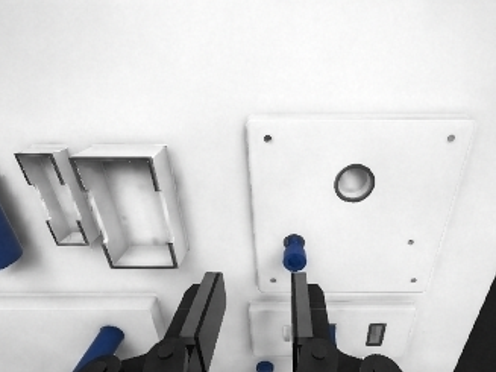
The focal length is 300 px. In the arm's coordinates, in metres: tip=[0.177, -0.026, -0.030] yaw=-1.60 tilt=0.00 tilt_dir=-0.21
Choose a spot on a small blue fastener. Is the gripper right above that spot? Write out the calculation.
Small blue fastener: at (290, 260)
Going straight down, the gripper lands at: (264, 238)
Gap right in the image: about 0.015 m
Gap up in the image: about -0.006 m
Image right, in the arm's axes = (cos(yaw), sin(yaw)) = (cos(-1.60), sin(-1.60)) = (-0.029, -1.000)
Image up, in the arm's axes = (-sin(yaw), cos(yaw)) = (1.000, -0.029)
Move = gap right * image right + gap up * image up = 0.015 * (-0.029, -1.000) + (-0.006) * (1.000, -0.029) = (-0.006, -0.015) m
Goal = tip + move = (0.177, -0.026) + (-0.006, -0.015) = (0.171, -0.041) m
Distance to move = sqrt((-0.006)^2 + (-0.015)^2) = 0.016 m
Lined up (within 0.02 m)? 0.016 < 0.02, so yes
